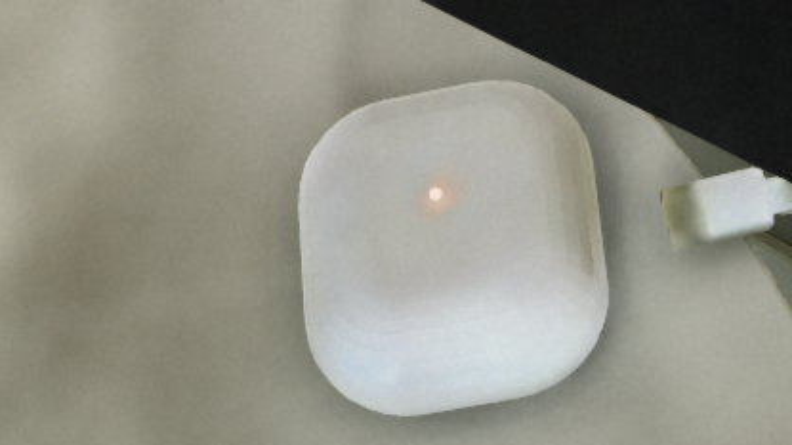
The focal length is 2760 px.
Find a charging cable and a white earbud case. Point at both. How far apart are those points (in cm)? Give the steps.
Charging cable: pixel (703, 222), depth ≈ 42.3 cm
White earbud case: pixel (485, 295), depth ≈ 40.9 cm
Difference in the image plane ≈ 3.6 cm
Depth difference = 42.3 - 40.9 = 1.4 cm
Total distance = √(difference in the image plane² + depth difference²) = √(3.6² + 1.4²) = 3.9 cm
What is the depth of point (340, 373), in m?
0.416
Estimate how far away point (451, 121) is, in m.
0.425
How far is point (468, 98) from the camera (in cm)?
42.7
